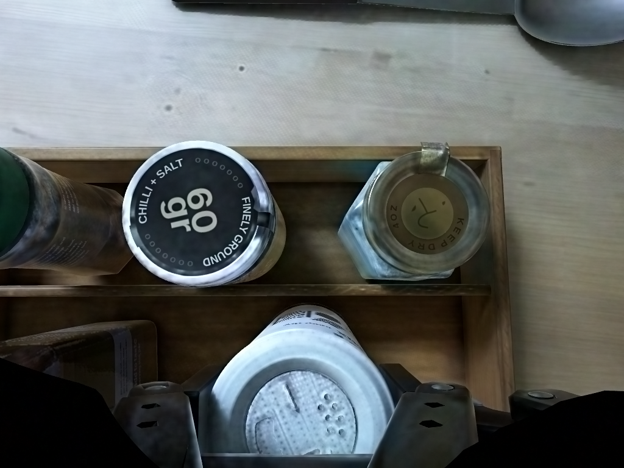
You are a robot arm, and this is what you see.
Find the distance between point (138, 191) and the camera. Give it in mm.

Close to 148 millimetres.

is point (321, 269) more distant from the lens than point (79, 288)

Yep.

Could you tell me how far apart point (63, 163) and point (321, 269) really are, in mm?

Around 139 millimetres, point to point.

